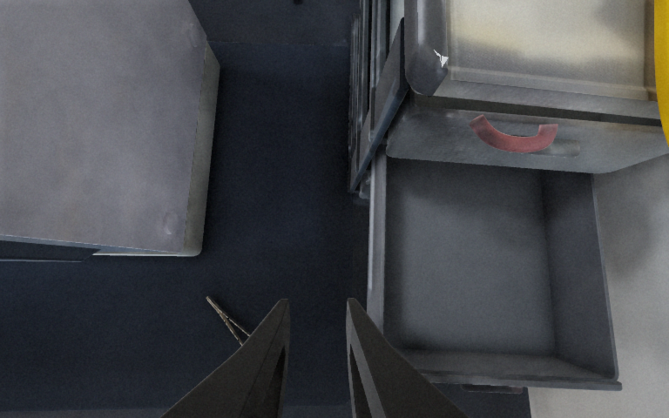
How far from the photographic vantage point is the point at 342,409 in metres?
0.214

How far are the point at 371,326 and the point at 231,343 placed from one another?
0.577ft

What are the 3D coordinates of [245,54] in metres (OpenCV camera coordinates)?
(-0.082, -0.141, 0.266)

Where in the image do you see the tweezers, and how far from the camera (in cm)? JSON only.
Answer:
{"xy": [222, 314], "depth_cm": 21.8}

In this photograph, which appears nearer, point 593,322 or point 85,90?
point 85,90

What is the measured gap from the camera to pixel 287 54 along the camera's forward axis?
268 mm

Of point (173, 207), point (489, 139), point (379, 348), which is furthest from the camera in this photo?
point (173, 207)

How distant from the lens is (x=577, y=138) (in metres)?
0.118

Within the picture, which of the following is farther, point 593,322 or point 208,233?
point 208,233

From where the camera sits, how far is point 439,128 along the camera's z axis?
0.116 m

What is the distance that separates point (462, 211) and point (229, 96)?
21.4cm

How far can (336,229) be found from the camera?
23.8 cm

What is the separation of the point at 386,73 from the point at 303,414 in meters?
0.230

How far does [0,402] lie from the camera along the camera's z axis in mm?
203

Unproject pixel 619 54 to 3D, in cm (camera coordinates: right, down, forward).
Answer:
(10.0, -5.4, 10.2)

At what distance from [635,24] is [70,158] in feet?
0.699

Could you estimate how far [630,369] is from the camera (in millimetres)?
165

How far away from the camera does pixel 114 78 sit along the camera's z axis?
13.2 cm
